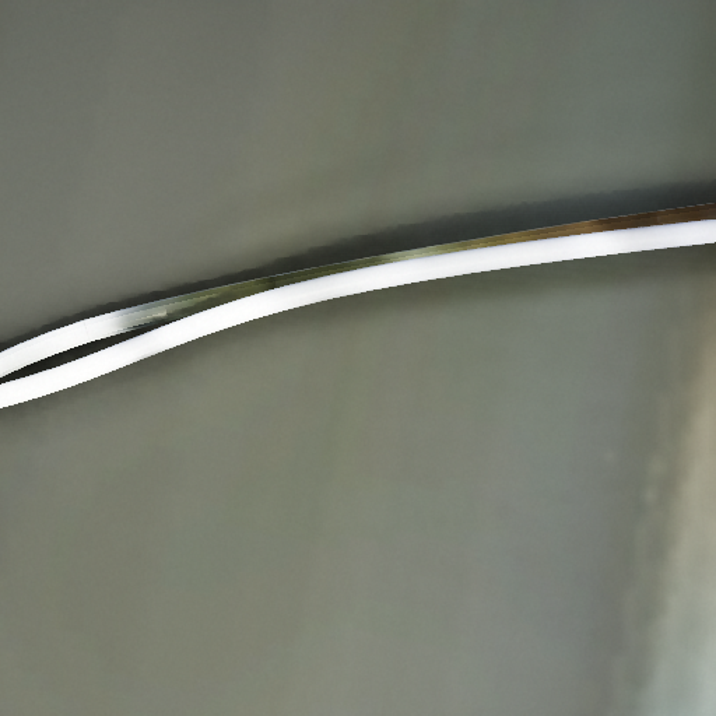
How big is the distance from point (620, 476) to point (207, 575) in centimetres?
8.5

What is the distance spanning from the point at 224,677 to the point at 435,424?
0.065 m

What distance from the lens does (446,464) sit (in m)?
0.287

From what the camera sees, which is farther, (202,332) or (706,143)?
(706,143)

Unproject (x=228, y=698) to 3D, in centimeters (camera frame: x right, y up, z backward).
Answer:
(-2.5, -6.7, -28.0)

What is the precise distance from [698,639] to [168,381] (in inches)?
4.63

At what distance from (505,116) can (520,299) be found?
0.125 ft

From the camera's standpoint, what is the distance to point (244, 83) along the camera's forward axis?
0.293 meters

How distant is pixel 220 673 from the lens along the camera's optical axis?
28.1 centimetres

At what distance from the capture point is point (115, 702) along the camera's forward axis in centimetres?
28.0

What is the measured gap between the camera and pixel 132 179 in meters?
0.290

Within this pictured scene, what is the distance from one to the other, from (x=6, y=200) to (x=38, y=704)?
10.0 centimetres

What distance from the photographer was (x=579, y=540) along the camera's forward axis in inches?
11.26

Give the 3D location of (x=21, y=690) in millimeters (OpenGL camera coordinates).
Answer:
(-66, -65, -279)

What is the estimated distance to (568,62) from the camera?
11.64 inches

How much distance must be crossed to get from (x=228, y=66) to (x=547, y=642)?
0.436 feet

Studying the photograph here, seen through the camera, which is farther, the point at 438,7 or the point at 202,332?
the point at 438,7

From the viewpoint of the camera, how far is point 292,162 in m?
0.292

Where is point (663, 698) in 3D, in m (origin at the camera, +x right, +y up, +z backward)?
(0.060, -0.067, -0.283)

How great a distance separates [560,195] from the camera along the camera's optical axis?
29.3 centimetres
